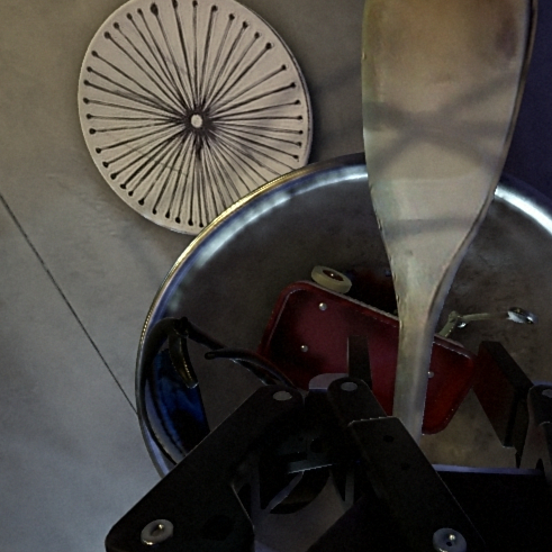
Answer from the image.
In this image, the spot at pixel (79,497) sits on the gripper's left.
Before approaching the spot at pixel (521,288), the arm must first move 5.6 centimeters to the right and 1.3 centimeters up.
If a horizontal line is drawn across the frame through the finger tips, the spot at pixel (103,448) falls below it.
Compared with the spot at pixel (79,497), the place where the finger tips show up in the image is higher.
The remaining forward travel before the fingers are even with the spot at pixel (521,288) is 5.1 centimeters.
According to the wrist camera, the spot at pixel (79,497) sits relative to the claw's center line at 12.9 centimeters down.
